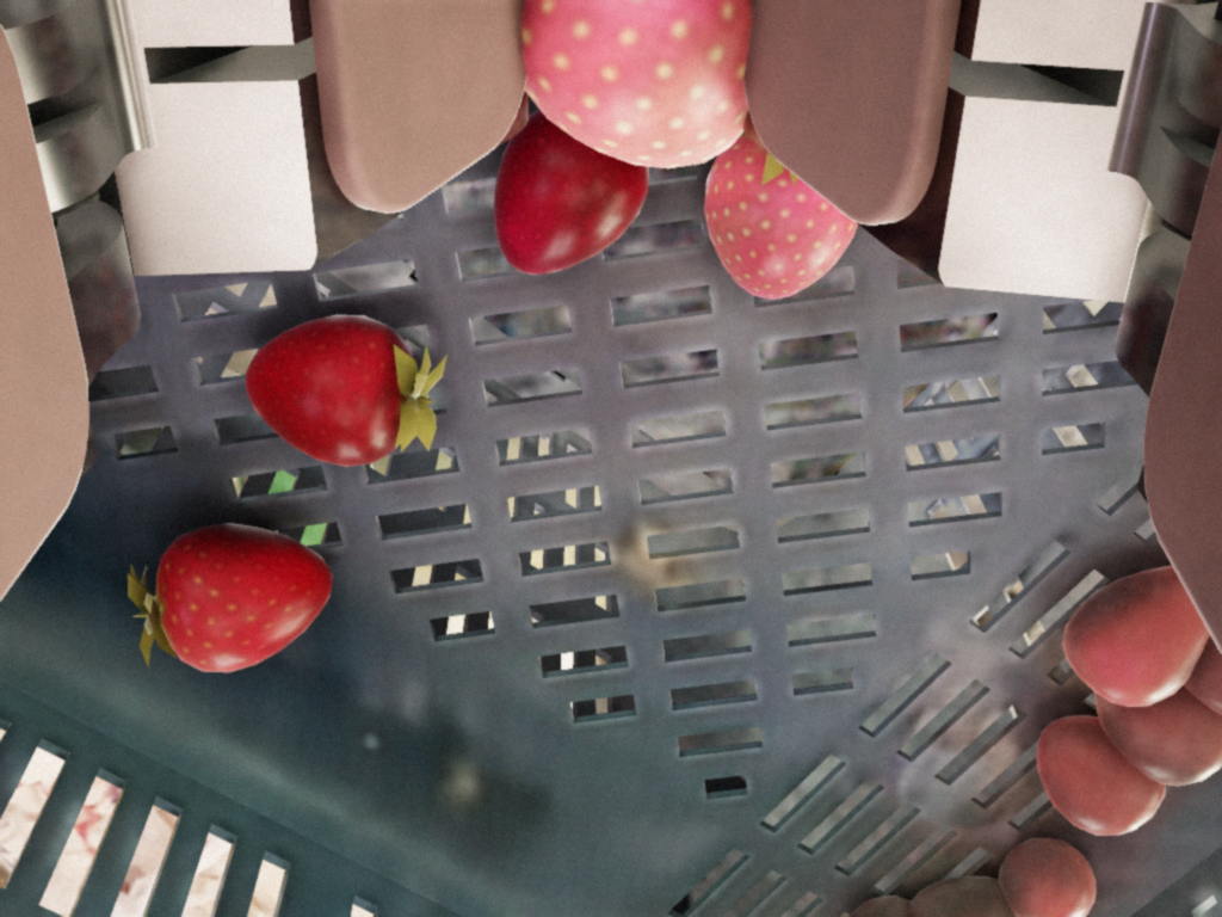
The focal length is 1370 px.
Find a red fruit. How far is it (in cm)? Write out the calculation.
Pixel: (1137, 656)
Endpoints: (1105, 586), (1165, 697)
Span in the image = √((1165 - 1105)² + (697 - 586)²) = 126 px
Physical span ≈ 2.7 cm
Distance = focal length × physical span / span in the image = 1370 × 2.7 / 126 = 29.4 cm
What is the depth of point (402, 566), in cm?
31.1
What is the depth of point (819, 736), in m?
0.336
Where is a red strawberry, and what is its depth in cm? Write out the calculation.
Pixel: (266, 590)
Endpoints: (139, 617), (331, 572)
Span in the image = √((331 - 139)² + (617 - 572)²) = 197 px
Physical span ≈ 4.1 cm
Distance = focal length × physical span / span in the image = 1370 × 4.1 / 197 = 28.5 cm
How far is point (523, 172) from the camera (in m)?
0.243
